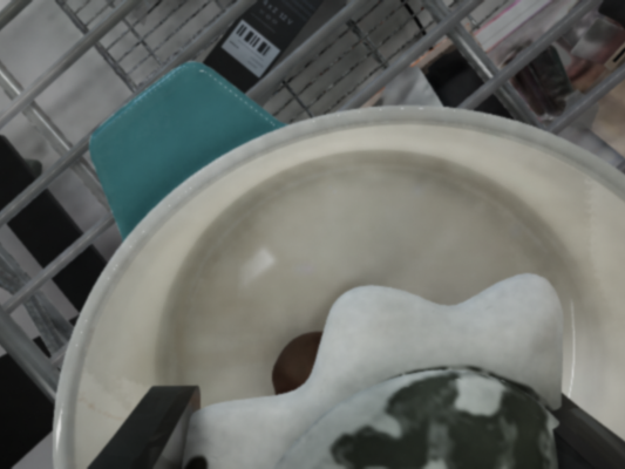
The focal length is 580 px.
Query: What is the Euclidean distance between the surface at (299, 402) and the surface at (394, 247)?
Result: Approximately 8.2cm
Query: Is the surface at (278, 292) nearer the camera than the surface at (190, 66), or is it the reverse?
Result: The surface at (190, 66)
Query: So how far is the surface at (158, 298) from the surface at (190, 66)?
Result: Approximately 6.4cm
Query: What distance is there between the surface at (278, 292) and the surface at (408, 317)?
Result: Approximately 8.4cm
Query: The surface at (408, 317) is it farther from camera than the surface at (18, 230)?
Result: Nope
